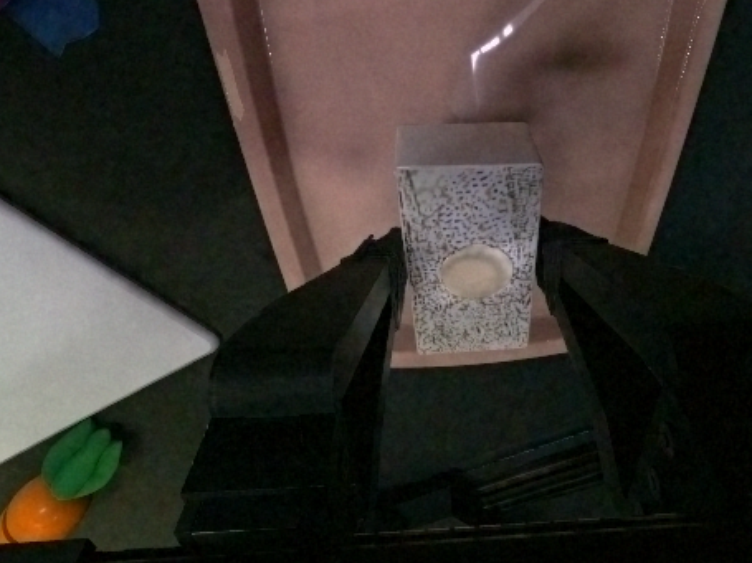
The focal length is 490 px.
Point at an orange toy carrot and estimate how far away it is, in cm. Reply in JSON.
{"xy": [47, 519], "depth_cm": 28.3}
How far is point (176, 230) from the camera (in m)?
0.200
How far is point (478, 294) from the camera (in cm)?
14.1
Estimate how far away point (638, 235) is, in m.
0.199
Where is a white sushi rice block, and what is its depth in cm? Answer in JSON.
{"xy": [471, 189], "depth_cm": 11.9}
